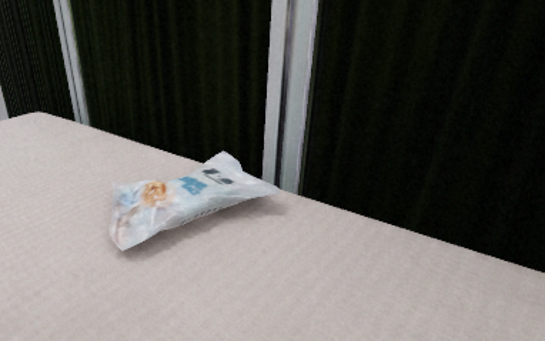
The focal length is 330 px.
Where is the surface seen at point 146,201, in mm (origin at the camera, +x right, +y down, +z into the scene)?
(-130, 31, 298)

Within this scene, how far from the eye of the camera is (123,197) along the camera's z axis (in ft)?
1.04

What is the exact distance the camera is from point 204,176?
351 mm

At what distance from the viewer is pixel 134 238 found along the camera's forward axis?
27.0 cm

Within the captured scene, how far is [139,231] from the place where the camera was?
275 millimetres

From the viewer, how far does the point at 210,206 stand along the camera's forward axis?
321mm

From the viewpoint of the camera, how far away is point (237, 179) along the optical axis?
0.37 meters

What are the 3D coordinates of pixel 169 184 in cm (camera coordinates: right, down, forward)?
(-11.6, 1.5, 32.6)

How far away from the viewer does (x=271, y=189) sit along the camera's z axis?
35.7 cm

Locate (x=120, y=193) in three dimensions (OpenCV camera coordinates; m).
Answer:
(-0.172, 0.026, 0.324)

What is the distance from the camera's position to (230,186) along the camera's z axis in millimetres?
345

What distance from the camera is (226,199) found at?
33.0 cm
